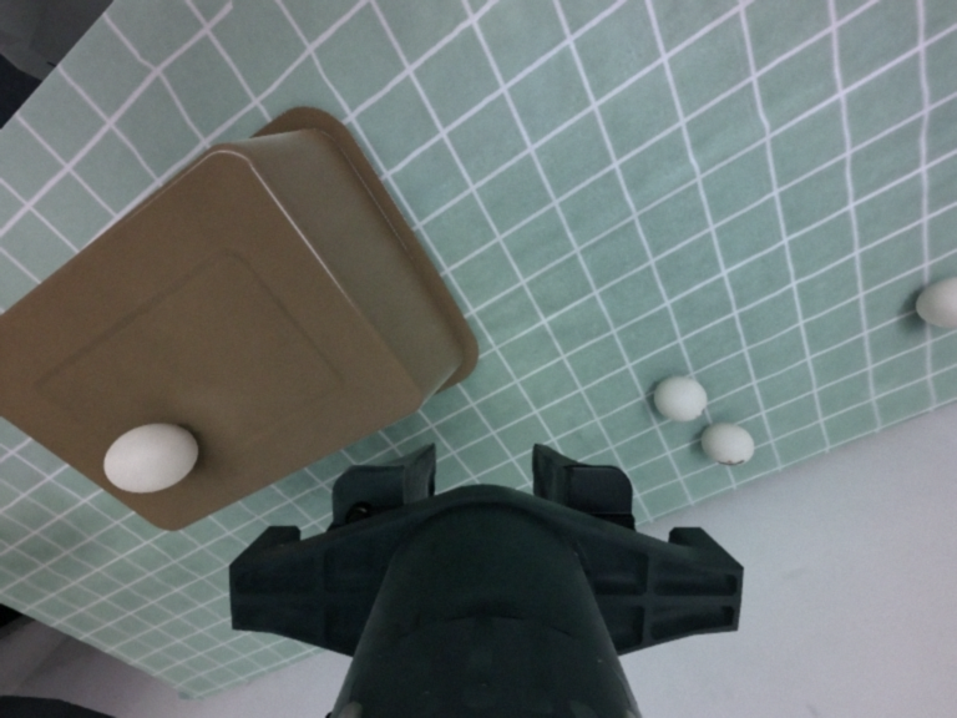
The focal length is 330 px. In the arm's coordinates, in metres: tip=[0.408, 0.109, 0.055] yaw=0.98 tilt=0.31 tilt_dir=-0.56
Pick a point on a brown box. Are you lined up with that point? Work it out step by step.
Brown box: at (249, 335)
Spot straight below the gripper: (478, 367)
Offset right in the picture: about -0.132 m
Offset up in the picture: about 0.064 m
Picture right, in the arm's axes = (cos(yaw), sin(yaw)) = (cos(0.98), sin(0.98)) = (0.557, 0.830)
Picture up, in the arm's axes = (-sin(yaw), cos(yaw)) = (-0.830, 0.557)
Move = offset right * picture right + offset up * picture up = -0.132 * (0.557, 0.830) + 0.064 * (-0.830, 0.557) = (-0.127, -0.074) m
Goal = tip + move = (0.408, 0.109) + (-0.127, -0.074) = (0.281, 0.035) m
Distance to move = sqrt((-0.127)^2 + (-0.074)^2) = 0.147 m
Lined up (within 0.02 m)? 0.147 >= 0.02, so no
